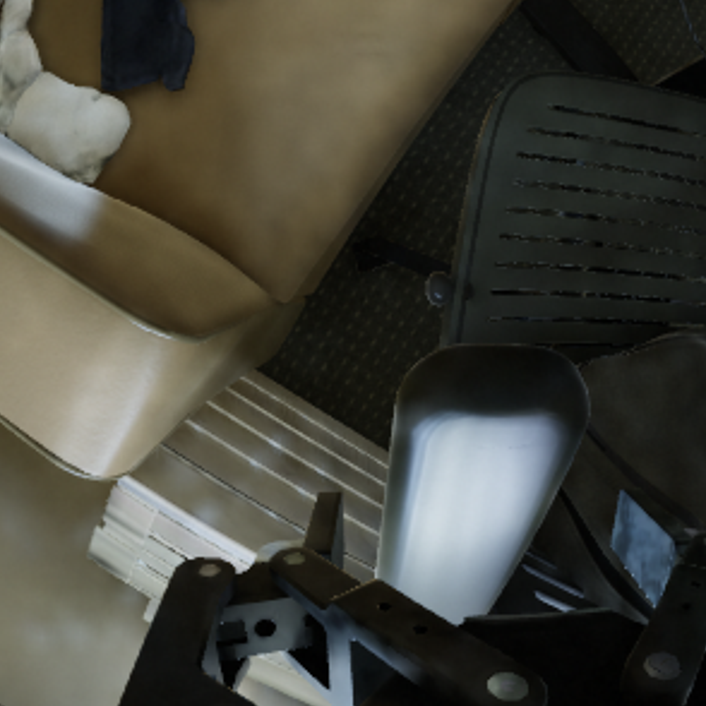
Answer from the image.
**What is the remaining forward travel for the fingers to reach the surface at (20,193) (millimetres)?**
around 150 mm

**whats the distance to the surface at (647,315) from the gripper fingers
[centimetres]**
around 43.4 cm

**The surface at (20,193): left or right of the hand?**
left

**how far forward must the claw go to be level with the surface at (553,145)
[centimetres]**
around 32.4 cm

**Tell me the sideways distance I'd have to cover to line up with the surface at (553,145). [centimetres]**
12.5 cm right

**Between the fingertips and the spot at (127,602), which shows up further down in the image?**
the spot at (127,602)

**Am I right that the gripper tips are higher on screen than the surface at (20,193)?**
no

